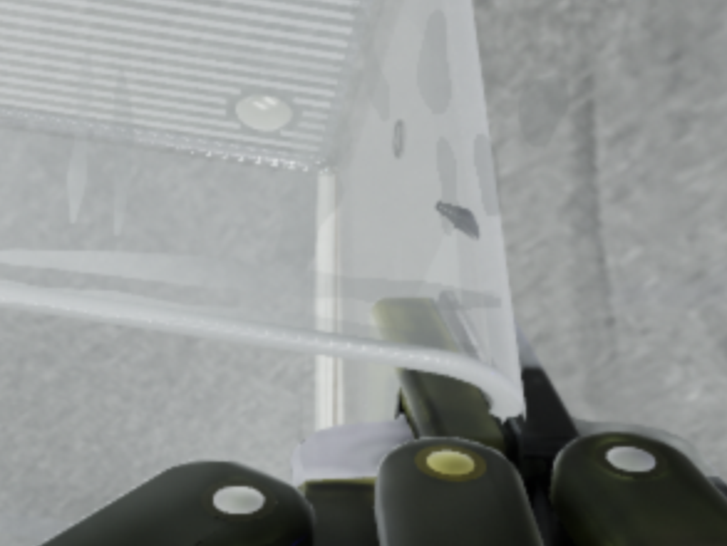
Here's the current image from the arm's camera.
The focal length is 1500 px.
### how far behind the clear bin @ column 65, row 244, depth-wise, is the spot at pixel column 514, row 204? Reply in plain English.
My estimate is 0.181 m.

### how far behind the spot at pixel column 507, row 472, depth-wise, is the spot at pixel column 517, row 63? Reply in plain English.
My estimate is 0.171 m.

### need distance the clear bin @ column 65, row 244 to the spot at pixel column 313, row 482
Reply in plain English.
The distance is about 0.030 m.

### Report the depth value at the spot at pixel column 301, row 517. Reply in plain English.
Its depth is about 0.116 m.

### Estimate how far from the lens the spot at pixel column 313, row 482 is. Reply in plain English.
It's about 0.132 m away.

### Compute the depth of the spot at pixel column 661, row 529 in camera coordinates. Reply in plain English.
Estimated at 0.117 m.

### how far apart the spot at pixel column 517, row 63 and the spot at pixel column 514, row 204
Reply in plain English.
Roughly 0.031 m.

